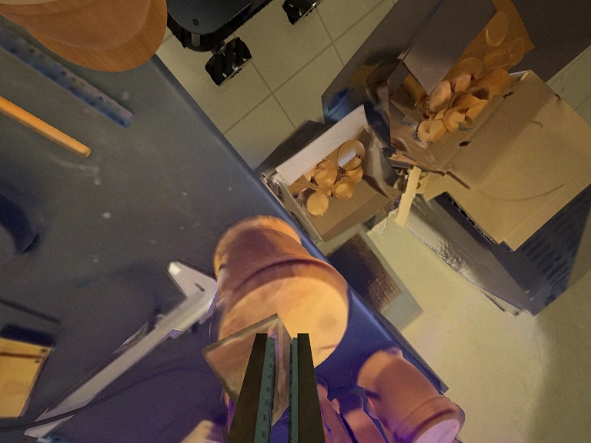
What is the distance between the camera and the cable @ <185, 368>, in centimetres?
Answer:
25.0 centimeters
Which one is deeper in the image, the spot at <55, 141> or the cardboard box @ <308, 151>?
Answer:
the cardboard box @ <308, 151>
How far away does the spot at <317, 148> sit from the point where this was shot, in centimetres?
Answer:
67.4 centimeters
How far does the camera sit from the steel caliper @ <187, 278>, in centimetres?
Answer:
22.1 centimeters
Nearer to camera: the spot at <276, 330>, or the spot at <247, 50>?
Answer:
the spot at <276, 330>
